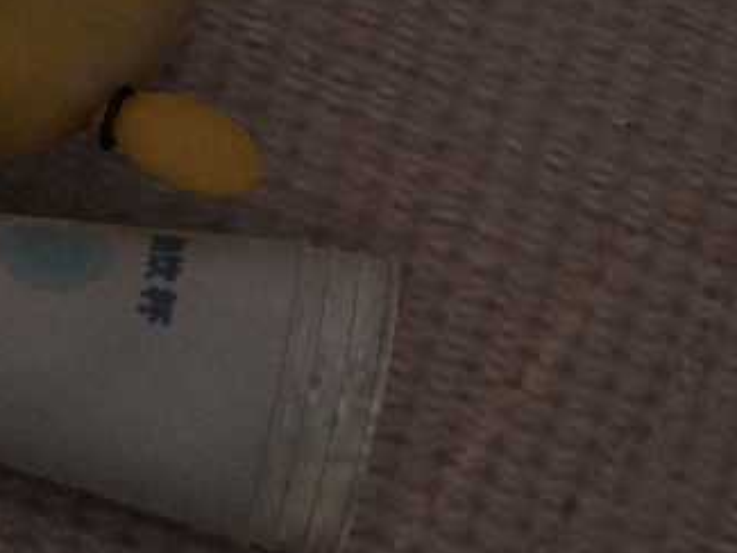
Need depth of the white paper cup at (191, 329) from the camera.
64.3 centimetres

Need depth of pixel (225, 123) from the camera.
64.5 centimetres

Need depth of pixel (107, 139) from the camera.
64.1 centimetres

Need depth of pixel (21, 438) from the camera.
65.0 centimetres

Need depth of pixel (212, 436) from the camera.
64.3 centimetres

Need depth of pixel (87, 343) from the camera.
64.2 centimetres

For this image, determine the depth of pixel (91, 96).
63.8 centimetres

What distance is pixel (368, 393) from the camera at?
64.3 centimetres

